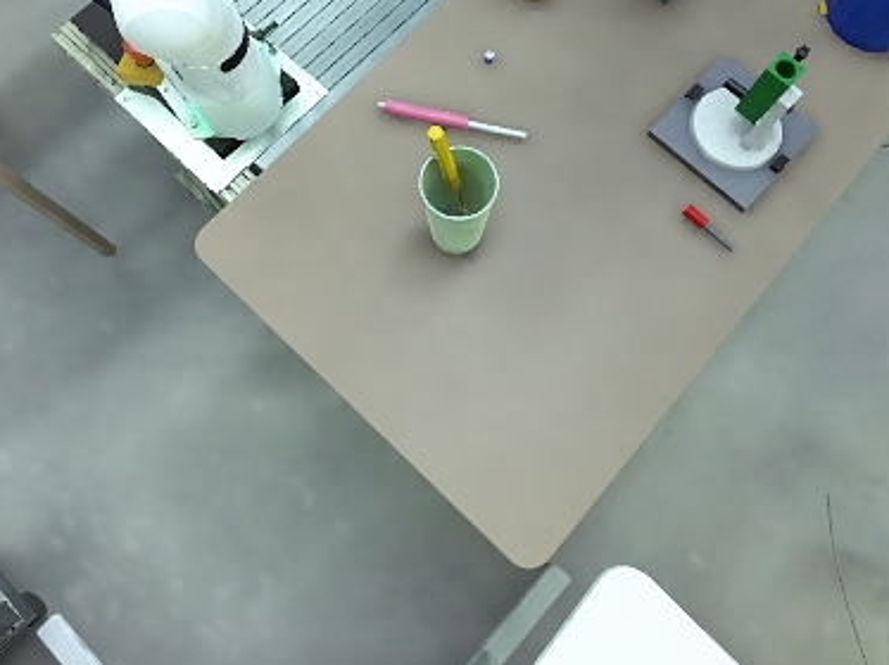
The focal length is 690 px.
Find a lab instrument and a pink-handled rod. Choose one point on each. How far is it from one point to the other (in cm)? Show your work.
Lab instrument: at (735, 115), depth ≈ 95.4 cm
Pink-handled rod: at (438, 119), depth ≈ 95.9 cm
Difference in the image plane ≈ 40.9 cm
Depth difference = 95.9 - 95.4 = 0.5 cm
Total distance = sqrt(difference in the image plane^2 + depth difference^2) = sqrt(40.9^2 + 0.5^2) = 40.9 cm
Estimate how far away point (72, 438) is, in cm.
171.9
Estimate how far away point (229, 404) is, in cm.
174.4
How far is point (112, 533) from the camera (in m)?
1.660
